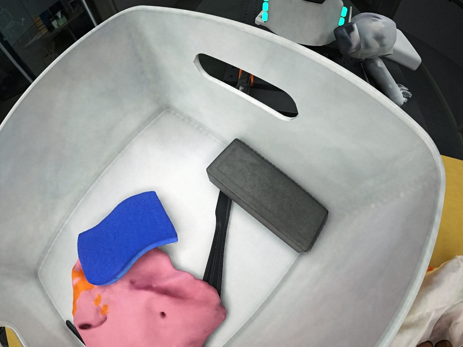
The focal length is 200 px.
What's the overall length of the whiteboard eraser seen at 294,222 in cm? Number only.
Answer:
12.9
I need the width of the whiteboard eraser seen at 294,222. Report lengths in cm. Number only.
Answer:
5.5
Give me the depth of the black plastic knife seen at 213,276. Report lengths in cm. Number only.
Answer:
18.6
